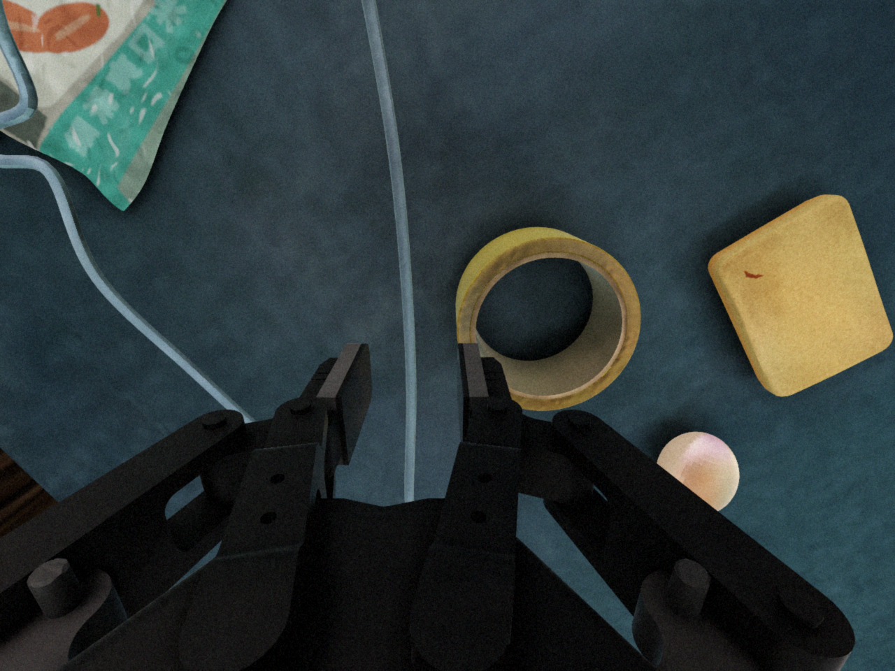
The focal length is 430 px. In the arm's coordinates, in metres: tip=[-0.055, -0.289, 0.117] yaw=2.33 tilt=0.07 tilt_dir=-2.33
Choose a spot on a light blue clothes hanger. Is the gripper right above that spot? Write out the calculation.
Light blue clothes hanger: at (410, 352)
Spot straight below the gripper: (430, 279)
Offset right in the picture ≈ -0.003 m
Offset up in the picture ≈ -0.004 m
Picture right, in the arm's axes = (cos(yaw), sin(yaw)) = (cos(2.33), sin(2.33)) = (-0.688, 0.725)
Picture up, in the arm's axes = (-sin(yaw), cos(yaw)) = (-0.725, -0.688)
Move = offset right × picture right + offset up × picture up = -0.003 × (-0.688, 0.725) + (-0.004) × (-0.725, -0.688) = (0.005, 0.001) m
Goal = tip + move = (-0.055, -0.289) + (0.005, 0.001) = (-0.050, -0.288) m
Length of the move = √(0.005² + 0.001²) = 0.005 m
Lined up (within 0.02 m)? 0.005 < 0.02, so yes
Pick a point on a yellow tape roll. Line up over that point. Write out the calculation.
Yellow tape roll: at (591, 372)
Spot straight below the gripper: (430, 279)
Offset right in the picture ≈ 0.097 m
Offset up in the picture ≈ -0.045 m
Picture right, in the arm's axes = (cos(yaw), sin(yaw)) = (cos(2.33), sin(2.33)) = (-0.688, 0.725)
Picture up, in the arm's axes = (-sin(yaw), cos(yaw)) = (-0.725, -0.688)
Move = offset right × picture right + offset up × picture up = 0.097 × (-0.688, 0.725) + (-0.045) × (-0.725, -0.688) = (-0.034, 0.101) m
Goal = tip + move = (-0.055, -0.289) + (-0.034, 0.101) = (-0.089, -0.188) m
Length of the move = √((-0.034)² + 0.101²) = 0.107 m
Lined up already (within 0.02 m)? 0.107 ≥ 0.02, so no
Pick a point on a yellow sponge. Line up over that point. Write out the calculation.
Yellow sponge: at (785, 301)
Spot straight below the gripper: (430, 279)
Offset right in the picture ≈ 0.214 m
Offset up in the picture ≈ -0.006 m
Picture right, in the arm's axes = (cos(yaw), sin(yaw)) = (cos(2.33), sin(2.33)) = (-0.688, 0.725)
Picture up, in the arm's axes = (-sin(yaw), cos(yaw)) = (-0.725, -0.688)
Move = offset right × picture right + offset up × picture up = 0.214 × (-0.688, 0.725) + (-0.006) × (-0.725, -0.688) = (-0.143, 0.159) m
Goal = tip + move = (-0.055, -0.289) + (-0.143, 0.159) = (-0.198, -0.130) m
Length of the move = √((-0.143)² + 0.159²) = 0.214 m
Lined up already (within 0.02 m)? 0.214 ≥ 0.02, so no
